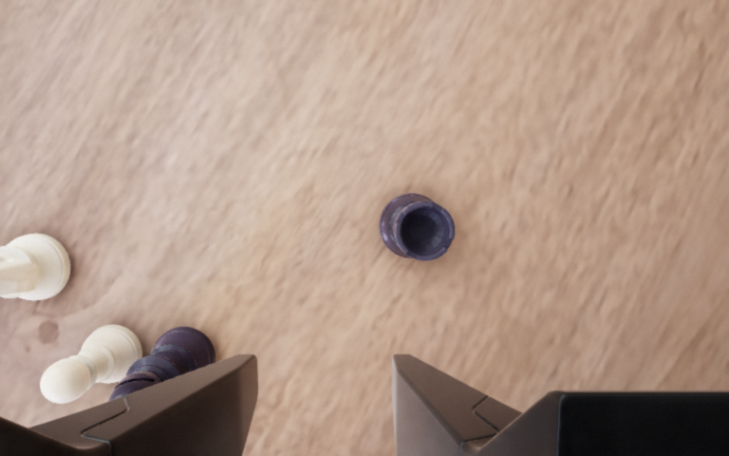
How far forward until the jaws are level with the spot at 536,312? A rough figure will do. 5 cm.
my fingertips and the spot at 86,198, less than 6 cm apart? No.
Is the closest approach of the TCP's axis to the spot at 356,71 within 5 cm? No.
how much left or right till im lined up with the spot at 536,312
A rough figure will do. 7 cm right.
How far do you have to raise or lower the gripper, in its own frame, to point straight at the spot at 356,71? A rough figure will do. 8 cm up.
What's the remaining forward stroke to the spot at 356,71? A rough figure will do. 6 cm.
